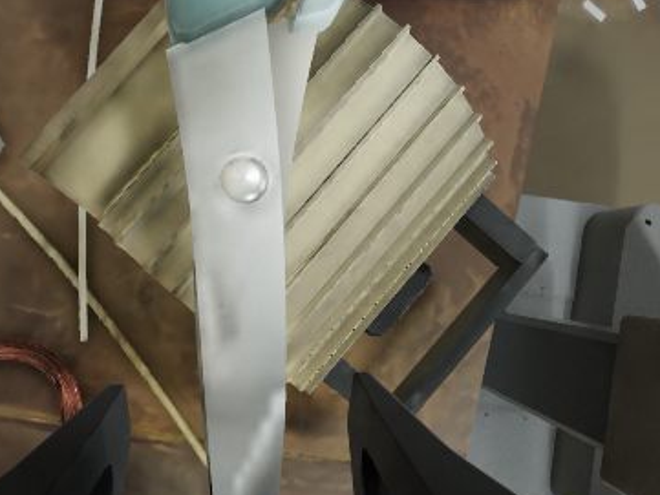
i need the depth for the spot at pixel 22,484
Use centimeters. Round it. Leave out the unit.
7
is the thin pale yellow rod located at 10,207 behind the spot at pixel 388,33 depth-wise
Yes
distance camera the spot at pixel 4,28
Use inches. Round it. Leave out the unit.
11
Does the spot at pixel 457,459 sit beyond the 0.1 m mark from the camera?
No
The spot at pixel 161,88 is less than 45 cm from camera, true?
Yes
